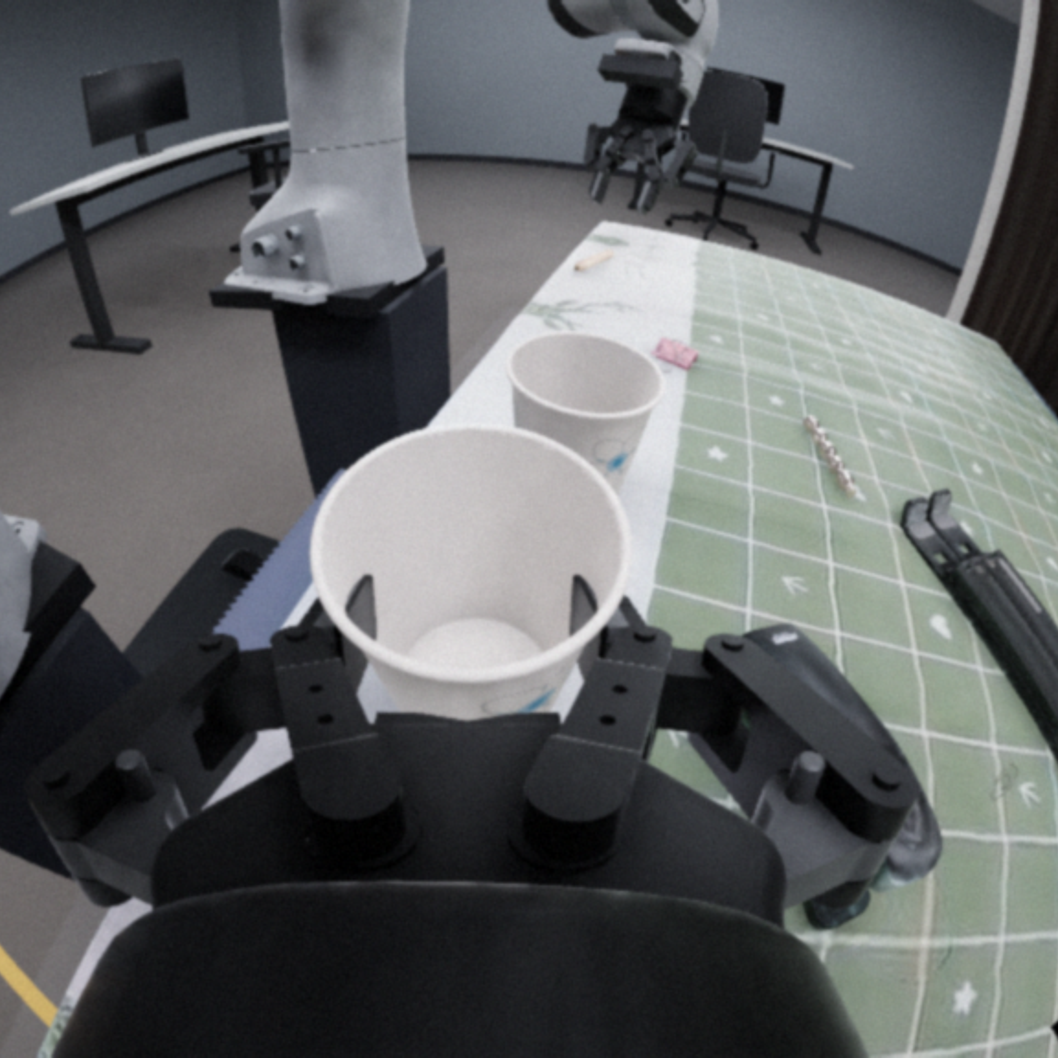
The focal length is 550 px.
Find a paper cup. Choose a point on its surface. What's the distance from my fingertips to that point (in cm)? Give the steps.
Where the fingertips would meet: pixel (472, 609), depth: about 15.5 cm
Paper cup: pixel (436, 557), depth: about 17.4 cm
Forward = object depth - fingertip depth = 17.4 - 15.5 = 1.9 cm
Right of the fingertips: about -1.2 cm
Down from the fingertips: about -1.4 cm
Total distance = sqrt(forward^2 + right^2 + down^2) = sqrt(1.9^2 + (-1.2)^2 + (-1.4)^2) = 2.6 cm
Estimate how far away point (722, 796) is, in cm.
18.2
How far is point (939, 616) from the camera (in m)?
0.24
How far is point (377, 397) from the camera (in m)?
0.55
